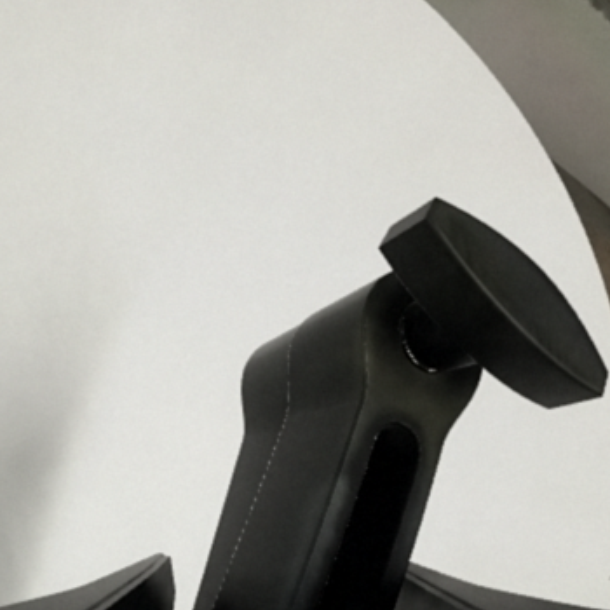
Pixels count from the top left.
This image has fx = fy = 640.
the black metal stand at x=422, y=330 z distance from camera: 94mm
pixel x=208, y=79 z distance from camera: 396mm
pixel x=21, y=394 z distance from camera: 291mm
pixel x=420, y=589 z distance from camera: 79mm
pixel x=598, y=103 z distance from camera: 1395mm
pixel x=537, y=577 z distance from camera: 410mm
